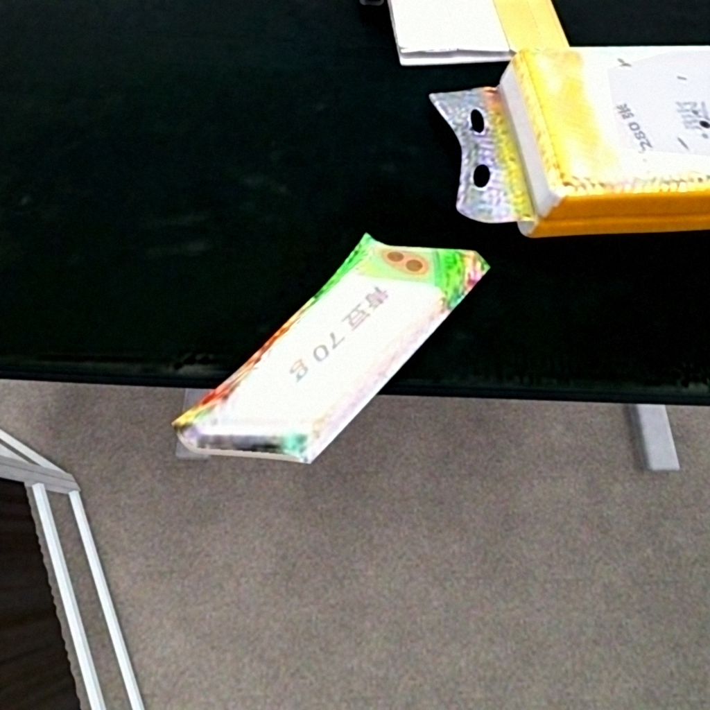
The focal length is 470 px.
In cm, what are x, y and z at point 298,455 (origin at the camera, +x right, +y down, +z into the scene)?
(-3.2, 5.7, 26.4)

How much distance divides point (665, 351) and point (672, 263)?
7.5cm

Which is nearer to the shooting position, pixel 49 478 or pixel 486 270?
pixel 486 270

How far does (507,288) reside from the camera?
1.083ft

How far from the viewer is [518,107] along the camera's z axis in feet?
1.09

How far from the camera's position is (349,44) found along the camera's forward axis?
42.1 cm

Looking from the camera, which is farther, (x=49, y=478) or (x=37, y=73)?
(x=49, y=478)

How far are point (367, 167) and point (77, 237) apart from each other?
0.22 meters

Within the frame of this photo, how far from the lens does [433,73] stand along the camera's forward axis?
41.0 centimetres

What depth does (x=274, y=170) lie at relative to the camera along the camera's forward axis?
0.36m

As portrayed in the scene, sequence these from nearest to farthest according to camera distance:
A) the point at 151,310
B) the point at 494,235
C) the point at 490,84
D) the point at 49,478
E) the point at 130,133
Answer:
the point at 151,310, the point at 494,235, the point at 130,133, the point at 490,84, the point at 49,478

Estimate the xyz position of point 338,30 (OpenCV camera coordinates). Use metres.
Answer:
(-0.015, -0.297, 0.427)

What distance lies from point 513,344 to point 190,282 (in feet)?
0.74

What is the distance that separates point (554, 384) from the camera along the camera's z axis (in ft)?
1.00

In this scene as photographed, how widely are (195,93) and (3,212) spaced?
0.576ft

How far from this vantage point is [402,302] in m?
0.29

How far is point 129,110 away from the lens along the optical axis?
1.247ft

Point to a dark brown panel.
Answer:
[21, 687]
